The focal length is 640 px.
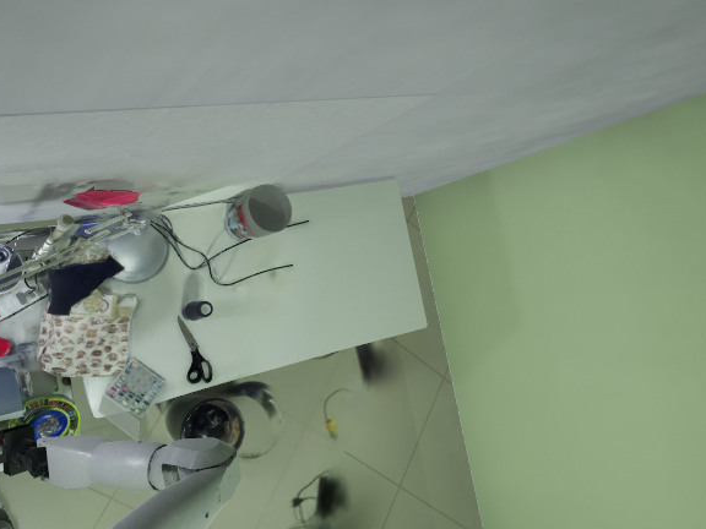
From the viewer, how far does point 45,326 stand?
1.67m

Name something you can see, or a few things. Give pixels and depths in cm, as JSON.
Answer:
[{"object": "grey cylindrical container", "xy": [276, 210], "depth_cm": 195.3}, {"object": "cream teapot print fabric", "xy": [112, 343], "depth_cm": 171.6}, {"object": "silver desk lamp", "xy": [134, 239], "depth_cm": 176.3}, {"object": "clear bobbin box", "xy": [140, 396], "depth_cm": 172.0}, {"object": "cream printed fabric", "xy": [113, 306], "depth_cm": 170.9}]

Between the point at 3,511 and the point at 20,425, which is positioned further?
the point at 3,511

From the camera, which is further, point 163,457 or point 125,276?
point 125,276

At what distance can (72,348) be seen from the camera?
1655 millimetres

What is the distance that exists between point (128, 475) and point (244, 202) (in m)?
0.82

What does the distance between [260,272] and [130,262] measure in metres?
0.40

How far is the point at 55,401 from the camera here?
1663mm

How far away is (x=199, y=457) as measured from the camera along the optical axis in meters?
1.25

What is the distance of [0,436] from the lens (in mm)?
1511

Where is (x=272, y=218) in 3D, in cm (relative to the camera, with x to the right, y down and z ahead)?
(-25.3, -14.2, 197.2)

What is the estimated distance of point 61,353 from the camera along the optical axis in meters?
1.64

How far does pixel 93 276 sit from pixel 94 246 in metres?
0.41

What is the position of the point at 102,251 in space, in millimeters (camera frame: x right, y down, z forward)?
(-672, -35, 1709)

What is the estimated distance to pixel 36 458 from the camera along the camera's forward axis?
4.607 ft

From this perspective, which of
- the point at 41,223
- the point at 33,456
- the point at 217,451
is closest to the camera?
the point at 41,223

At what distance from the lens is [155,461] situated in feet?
4.25

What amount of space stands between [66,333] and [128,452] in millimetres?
478
